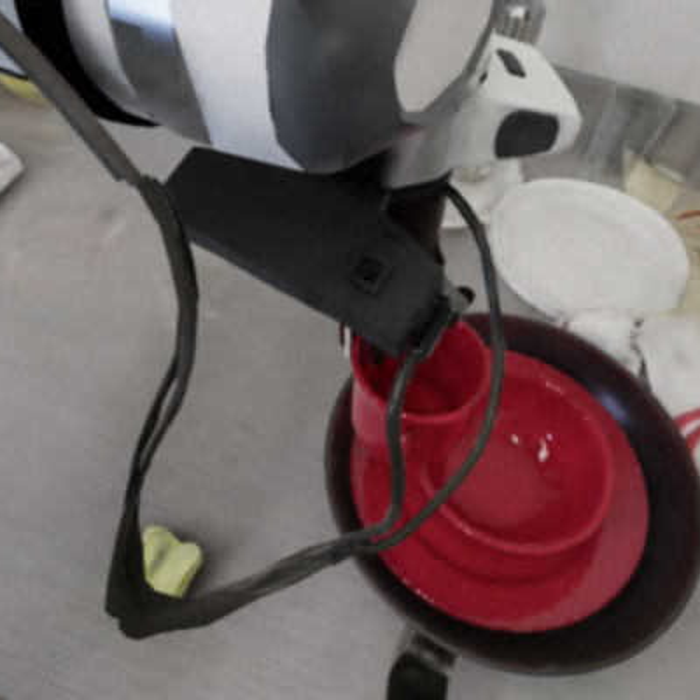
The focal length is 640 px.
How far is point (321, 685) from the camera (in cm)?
46.7
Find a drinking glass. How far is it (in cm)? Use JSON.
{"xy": [646, 112], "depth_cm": 76.6}
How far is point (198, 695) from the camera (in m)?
0.455
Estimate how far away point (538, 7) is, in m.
0.628
